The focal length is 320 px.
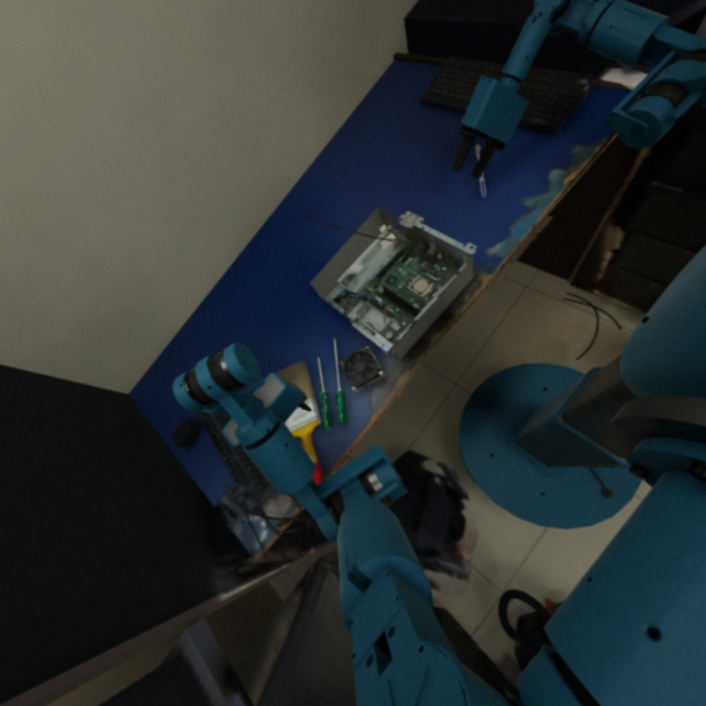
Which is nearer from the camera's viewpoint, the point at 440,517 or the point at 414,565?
the point at 414,565

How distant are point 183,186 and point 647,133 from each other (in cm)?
100.7

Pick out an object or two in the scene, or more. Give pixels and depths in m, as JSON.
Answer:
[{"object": "open grey computer case", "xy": [416, 300], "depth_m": 0.810}]

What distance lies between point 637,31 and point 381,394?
0.807 metres

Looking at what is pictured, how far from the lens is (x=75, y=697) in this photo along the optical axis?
2.344 feet

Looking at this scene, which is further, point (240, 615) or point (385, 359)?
point (240, 615)

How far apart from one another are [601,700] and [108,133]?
1.058m

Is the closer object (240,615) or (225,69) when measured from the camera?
(225,69)

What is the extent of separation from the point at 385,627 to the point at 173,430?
90.3 centimetres

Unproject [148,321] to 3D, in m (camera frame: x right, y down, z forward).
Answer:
(-0.630, -0.093, 0.964)

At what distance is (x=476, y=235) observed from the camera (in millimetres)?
836

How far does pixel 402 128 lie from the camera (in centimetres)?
104.8

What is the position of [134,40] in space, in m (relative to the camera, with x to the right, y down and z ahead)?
(-0.446, -0.632, 0.659)

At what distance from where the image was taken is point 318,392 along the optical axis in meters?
0.822

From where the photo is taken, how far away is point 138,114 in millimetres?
717

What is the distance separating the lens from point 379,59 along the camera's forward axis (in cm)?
112.7

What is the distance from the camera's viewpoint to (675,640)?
0.450 ft

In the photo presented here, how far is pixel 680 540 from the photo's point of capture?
0.157 meters
